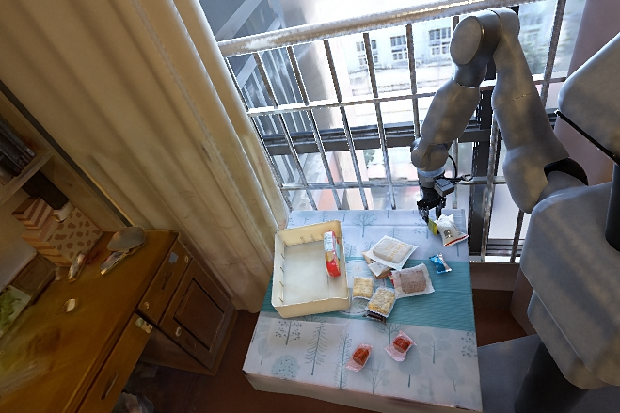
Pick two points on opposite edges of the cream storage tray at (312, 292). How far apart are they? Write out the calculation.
Actual size ~ 32.9 cm
Edge pixels: (302, 225), (312, 314)
Size in the image = sqrt((312 - 302)**2 + (314 - 225)**2) = 90 px
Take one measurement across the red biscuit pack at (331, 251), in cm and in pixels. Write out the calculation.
Actual size ~ 17.4 cm
Edge pixels: (330, 230), (334, 277)
Size in the image = sqrt((334 - 330)**2 + (277 - 230)**2) = 47 px
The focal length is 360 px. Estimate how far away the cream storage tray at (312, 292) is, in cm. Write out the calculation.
Depth = focal length * actual size / size in the image = 360 * 32.9 / 90 = 131.6 cm
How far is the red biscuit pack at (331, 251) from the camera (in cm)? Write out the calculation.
Depth = focal length * actual size / size in the image = 360 * 17.4 / 47 = 133.3 cm
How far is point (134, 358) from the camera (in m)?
1.346
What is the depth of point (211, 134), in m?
1.080
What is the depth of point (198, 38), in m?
0.912
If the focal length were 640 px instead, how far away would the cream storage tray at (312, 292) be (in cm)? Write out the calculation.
Depth = focal length * actual size / size in the image = 640 * 32.9 / 90 = 234.0 cm
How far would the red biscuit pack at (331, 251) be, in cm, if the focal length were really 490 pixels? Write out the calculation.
Depth = focal length * actual size / size in the image = 490 * 17.4 / 47 = 181.4 cm
